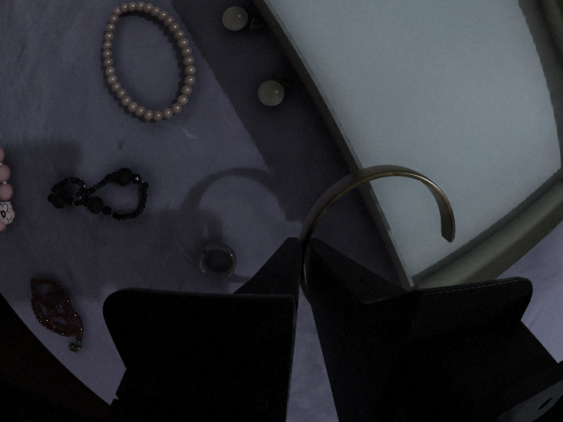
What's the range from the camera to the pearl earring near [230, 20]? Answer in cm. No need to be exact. 12 cm
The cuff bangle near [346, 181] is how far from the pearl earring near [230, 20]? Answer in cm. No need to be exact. 10 cm
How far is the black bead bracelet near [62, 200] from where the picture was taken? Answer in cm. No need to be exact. 14 cm
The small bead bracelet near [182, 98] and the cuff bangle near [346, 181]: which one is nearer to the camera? the cuff bangle
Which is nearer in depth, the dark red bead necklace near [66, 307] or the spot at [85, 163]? the spot at [85, 163]
